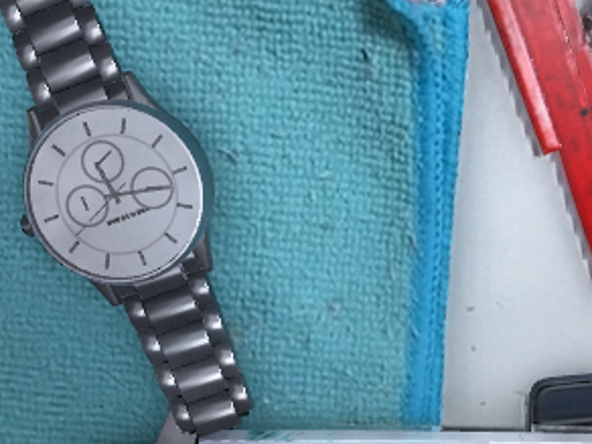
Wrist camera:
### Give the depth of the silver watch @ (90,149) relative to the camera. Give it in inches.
Roughly 7.0in.

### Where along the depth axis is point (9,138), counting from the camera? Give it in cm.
Somewhere near 18.7cm.

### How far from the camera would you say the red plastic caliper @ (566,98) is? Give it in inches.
Somewhere near 6.9in.

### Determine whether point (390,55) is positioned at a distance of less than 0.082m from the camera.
no

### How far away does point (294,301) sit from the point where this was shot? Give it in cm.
Estimated at 18.8cm.

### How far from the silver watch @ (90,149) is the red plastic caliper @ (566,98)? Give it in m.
0.099m

